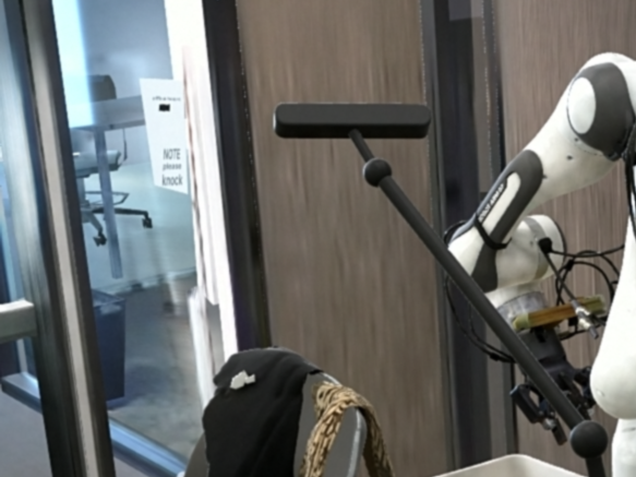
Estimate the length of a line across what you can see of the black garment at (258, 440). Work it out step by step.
True size ≈ 13.6 cm
Opposite edges: (204, 433), (296, 445)
Size in the image = sqrt((296 - 204)^2 + (445 - 433)^2) = 93 px
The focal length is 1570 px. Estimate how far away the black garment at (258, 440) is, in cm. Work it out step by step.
Distance = focal length * true size / size in the image = 1570 * 13.6 / 93 = 229.6 cm
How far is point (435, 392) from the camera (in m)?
4.325
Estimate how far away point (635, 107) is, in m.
1.932
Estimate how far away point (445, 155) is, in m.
3.438
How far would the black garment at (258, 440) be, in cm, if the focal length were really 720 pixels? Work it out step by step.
Distance = focal length * true size / size in the image = 720 * 13.6 / 93 = 105.3 cm
